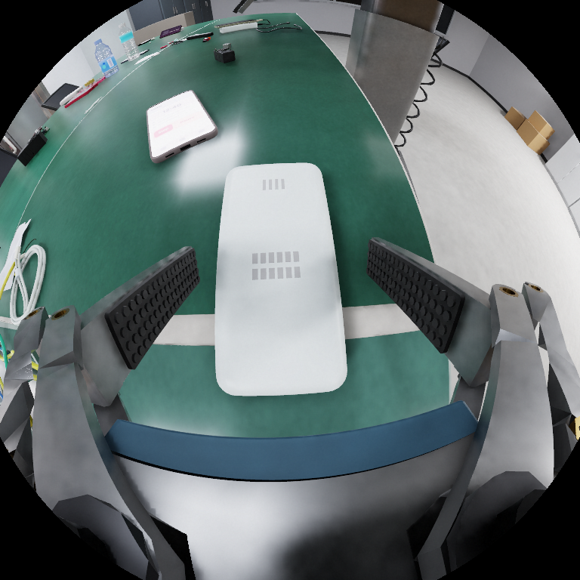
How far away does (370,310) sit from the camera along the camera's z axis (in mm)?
144

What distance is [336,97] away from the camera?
221 mm

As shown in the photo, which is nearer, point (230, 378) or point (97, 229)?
point (230, 378)

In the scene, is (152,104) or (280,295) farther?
(152,104)

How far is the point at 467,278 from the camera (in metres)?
0.957

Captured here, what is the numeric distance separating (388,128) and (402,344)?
0.504 meters

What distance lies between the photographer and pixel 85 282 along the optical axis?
145 mm

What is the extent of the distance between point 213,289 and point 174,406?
0.086 meters

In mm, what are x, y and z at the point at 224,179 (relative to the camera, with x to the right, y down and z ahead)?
(-56, -95, 172)

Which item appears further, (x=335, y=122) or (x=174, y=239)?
(x=335, y=122)

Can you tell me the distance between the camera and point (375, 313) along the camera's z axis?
0.144m

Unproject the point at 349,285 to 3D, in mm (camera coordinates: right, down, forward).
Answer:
(40, -3, 147)

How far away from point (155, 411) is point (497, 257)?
1.719m

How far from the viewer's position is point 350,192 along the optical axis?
6.66 inches

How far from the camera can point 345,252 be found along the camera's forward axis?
6.04 inches

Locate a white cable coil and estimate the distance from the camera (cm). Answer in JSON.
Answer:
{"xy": [39, 273], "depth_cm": 13.9}

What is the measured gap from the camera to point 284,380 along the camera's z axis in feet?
0.332

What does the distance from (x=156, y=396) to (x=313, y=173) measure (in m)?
0.186

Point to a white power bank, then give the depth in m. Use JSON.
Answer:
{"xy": [260, 312], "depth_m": 0.110}
